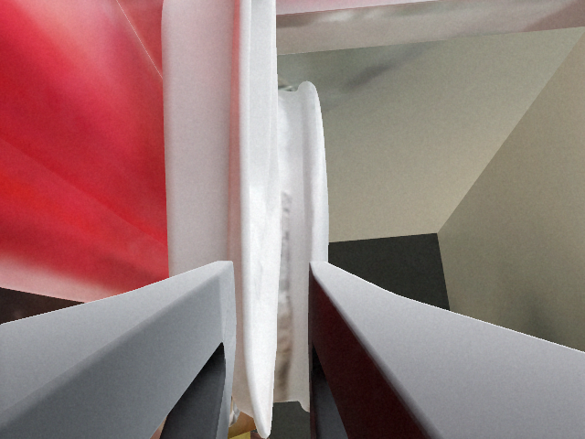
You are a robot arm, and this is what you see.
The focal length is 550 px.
**Question:** depth from camera for the surface at x=14, y=72
**Answer:** 0.072 meters

**Question:** how far the surface at x=69, y=289 from the surface at x=248, y=321
**Answer:** 0.057 meters

**Question:** what is distance of the surface at x=2, y=274 to the camera
**Answer:** 0.109 meters

**Question:** the depth at the surface at x=248, y=321?
**Answer:** 0.108 meters

**Question:** What depth would a depth sensor at the camera report for the surface at x=264, y=77?
**Answer:** 0.249 meters

**Question:** Is the surface at x=69, y=289 out past 0.1 meters from the camera?
**Answer:** yes

**Question:** What is the distance between the camera and the surface at x=164, y=292?
**Answer:** 0.056 meters

**Question:** How much distance separates the camera from the surface at x=212, y=135?
**Answer:** 0.109 meters

